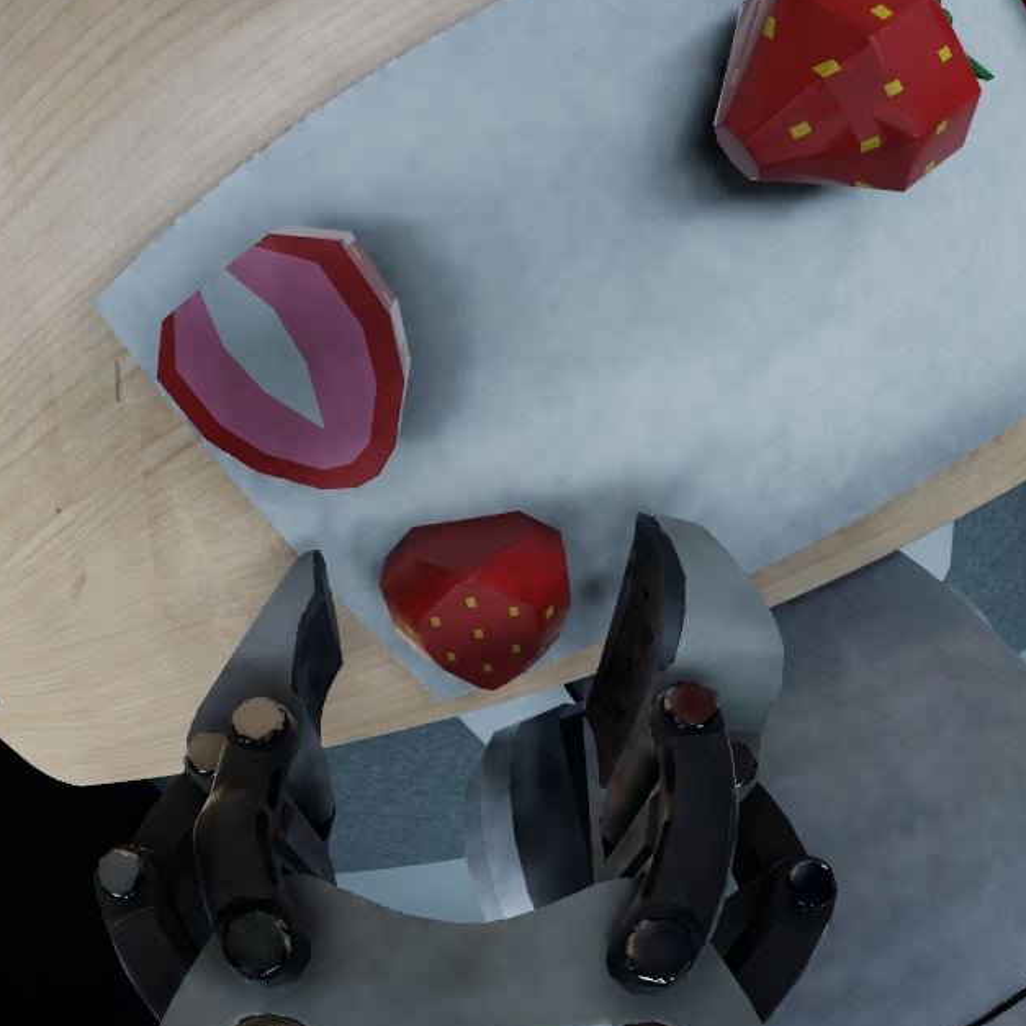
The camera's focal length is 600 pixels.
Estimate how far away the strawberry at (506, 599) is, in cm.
13.0
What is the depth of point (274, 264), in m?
0.083
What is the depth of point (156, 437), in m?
0.130
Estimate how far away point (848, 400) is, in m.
0.111
